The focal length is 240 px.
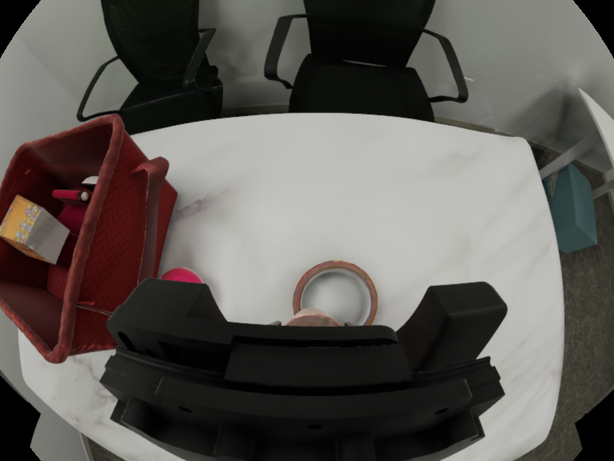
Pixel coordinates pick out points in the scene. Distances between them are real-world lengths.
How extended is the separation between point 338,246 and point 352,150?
150 mm

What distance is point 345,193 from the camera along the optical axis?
1.078 ft

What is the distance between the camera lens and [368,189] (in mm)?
330

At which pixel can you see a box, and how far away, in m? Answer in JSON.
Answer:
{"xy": [40, 226], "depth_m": 0.192}

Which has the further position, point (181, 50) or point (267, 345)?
point (181, 50)

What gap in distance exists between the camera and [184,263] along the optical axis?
306 mm

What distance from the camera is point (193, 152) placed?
35.5 centimetres

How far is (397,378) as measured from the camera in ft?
0.100

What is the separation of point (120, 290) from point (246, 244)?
172 mm

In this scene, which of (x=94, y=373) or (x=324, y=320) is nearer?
(x=324, y=320)

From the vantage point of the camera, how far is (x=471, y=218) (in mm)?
316

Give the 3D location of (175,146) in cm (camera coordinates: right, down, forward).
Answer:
(-22.7, -14.4, 36.0)

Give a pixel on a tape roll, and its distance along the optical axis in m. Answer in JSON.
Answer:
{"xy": [368, 320], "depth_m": 0.246}

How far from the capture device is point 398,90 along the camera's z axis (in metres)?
0.752

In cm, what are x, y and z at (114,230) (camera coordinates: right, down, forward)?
(-19.1, 0.0, 18.8)

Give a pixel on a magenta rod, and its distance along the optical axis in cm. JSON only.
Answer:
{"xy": [56, 194], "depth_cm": 26.3}

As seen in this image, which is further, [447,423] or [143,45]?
[143,45]

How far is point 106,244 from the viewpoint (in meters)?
0.178

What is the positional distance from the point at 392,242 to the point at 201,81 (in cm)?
96.0

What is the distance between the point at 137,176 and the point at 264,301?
0.697 feet
